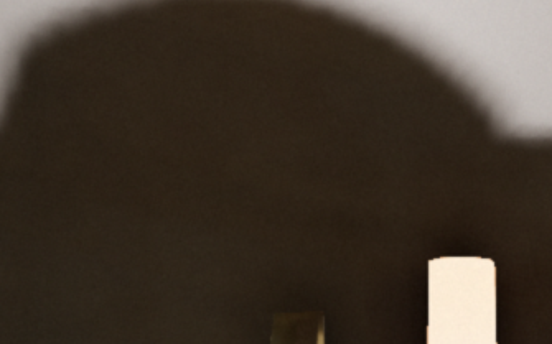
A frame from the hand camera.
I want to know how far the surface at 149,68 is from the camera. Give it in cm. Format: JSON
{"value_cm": 18.7}
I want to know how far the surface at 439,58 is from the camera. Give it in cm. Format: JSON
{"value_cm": 18.3}
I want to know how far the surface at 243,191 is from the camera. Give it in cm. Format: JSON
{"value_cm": 18.8}
